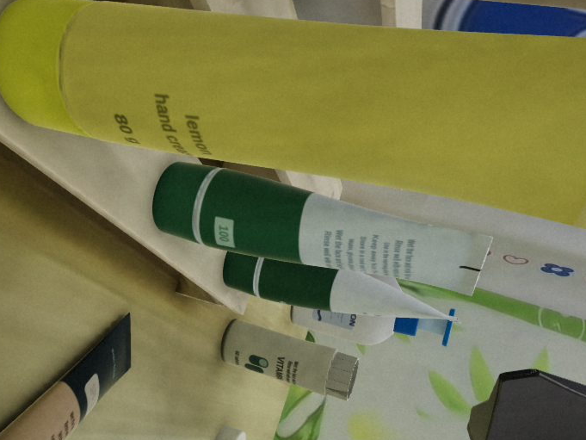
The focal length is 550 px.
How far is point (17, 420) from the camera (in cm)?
23.3
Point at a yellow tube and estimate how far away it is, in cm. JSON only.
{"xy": [496, 133], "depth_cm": 10.9}
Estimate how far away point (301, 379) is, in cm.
43.6
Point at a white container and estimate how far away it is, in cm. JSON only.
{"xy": [315, 371], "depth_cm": 42.9}
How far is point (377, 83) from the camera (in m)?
0.107
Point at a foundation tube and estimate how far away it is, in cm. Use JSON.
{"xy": [48, 418], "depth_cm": 23.8}
